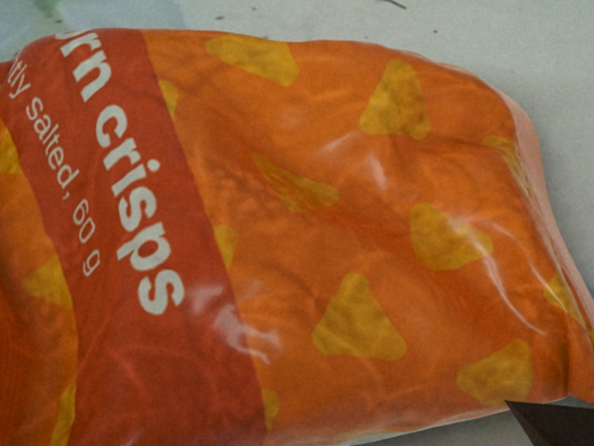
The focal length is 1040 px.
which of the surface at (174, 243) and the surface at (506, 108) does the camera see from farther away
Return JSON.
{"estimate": "surface at (506, 108)"}
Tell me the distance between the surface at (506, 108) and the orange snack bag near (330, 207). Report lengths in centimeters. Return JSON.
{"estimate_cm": 5.4}
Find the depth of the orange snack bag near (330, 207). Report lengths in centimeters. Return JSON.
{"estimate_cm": 22.1}
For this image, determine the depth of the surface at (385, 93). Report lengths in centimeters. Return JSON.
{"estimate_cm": 22.9}
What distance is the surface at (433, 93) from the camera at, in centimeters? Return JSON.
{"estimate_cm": 23.6}
